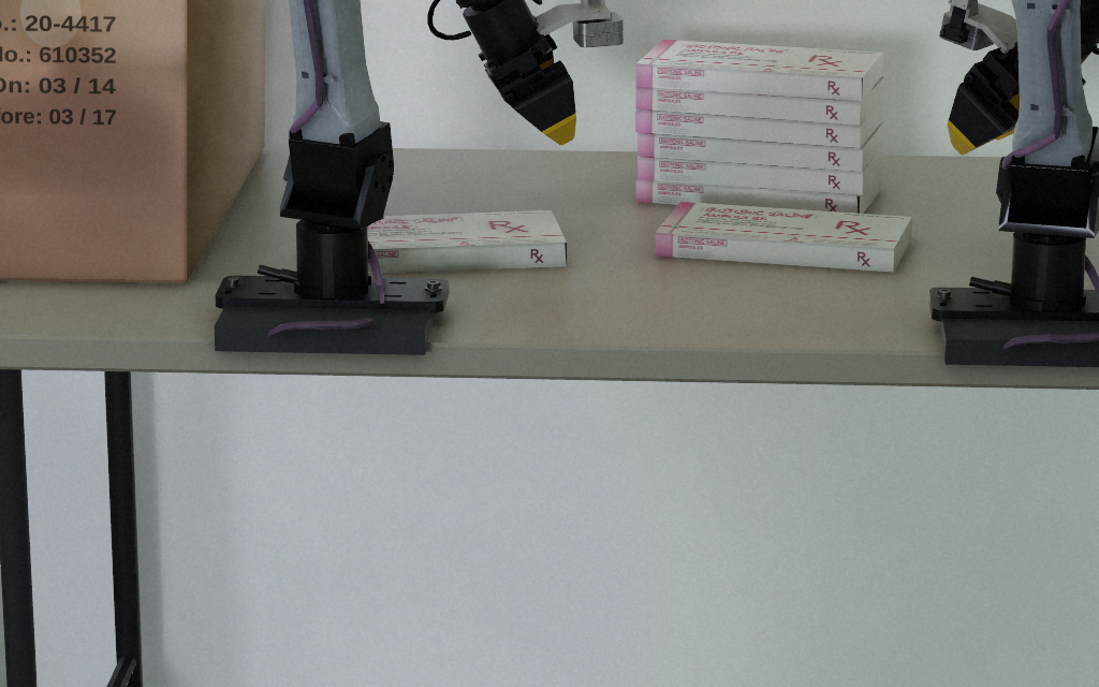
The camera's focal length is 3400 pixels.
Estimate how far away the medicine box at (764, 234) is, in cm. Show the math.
True span: about 23.1 cm
Edge pixels: (659, 228), (908, 244)
Span in the image = sqrt((908 - 659)^2 + (244 - 228)^2) = 250 px
Distance = focal length * true span / span in the image = 3400 * 23.1 / 250 = 314.2 cm
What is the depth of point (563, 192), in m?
3.377
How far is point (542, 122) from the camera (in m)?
3.103
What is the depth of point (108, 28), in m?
3.011
